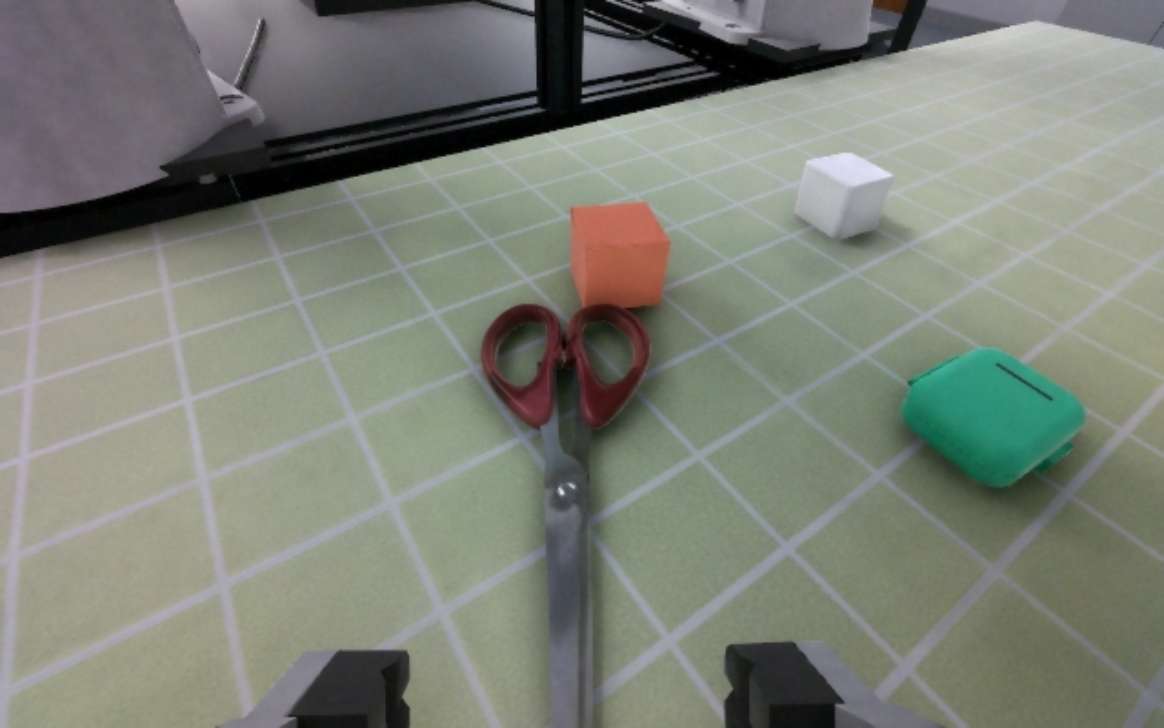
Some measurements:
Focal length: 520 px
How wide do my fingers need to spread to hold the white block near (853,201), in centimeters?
~4.4 cm

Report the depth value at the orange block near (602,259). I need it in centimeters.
~21.0 cm

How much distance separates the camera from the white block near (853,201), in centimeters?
~26.3 cm

